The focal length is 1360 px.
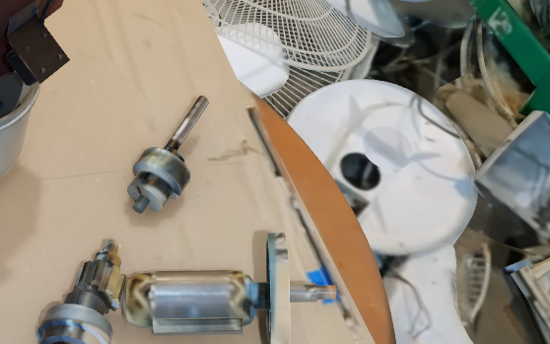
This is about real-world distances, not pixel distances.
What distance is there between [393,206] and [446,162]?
11.5 centimetres

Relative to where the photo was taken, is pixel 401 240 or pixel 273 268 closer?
pixel 273 268

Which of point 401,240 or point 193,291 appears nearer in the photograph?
point 193,291

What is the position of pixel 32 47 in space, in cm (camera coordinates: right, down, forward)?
(-14.7, -7.5, 82.0)

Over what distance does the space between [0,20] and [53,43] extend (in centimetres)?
4.8

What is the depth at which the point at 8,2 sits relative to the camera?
0.780 metres

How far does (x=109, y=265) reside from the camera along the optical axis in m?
0.883

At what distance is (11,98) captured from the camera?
0.907m

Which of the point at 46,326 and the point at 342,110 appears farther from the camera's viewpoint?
the point at 342,110

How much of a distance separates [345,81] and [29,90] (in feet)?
3.068

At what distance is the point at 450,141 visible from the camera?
1.799m

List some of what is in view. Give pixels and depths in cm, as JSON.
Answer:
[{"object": "metal shaft", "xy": [166, 183], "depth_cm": 94.0}, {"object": "rotor", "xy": [159, 299], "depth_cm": 86.8}]

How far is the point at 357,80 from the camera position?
5.980 ft

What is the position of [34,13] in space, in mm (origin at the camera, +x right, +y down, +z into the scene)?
(-145, -95, 817)

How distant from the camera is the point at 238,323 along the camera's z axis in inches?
34.33

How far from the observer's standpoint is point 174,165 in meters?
0.941

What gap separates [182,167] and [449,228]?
833 millimetres

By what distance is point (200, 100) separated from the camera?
979 millimetres
